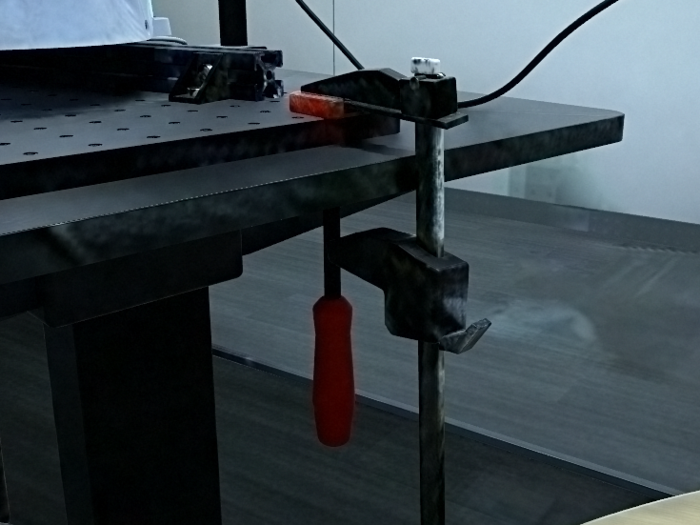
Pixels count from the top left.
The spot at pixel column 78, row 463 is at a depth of 40.2 cm.
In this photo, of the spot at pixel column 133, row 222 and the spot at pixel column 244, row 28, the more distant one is the spot at pixel column 244, row 28.
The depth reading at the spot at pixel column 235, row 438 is 186.9 cm.
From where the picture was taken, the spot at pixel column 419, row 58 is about 35.1 cm away.
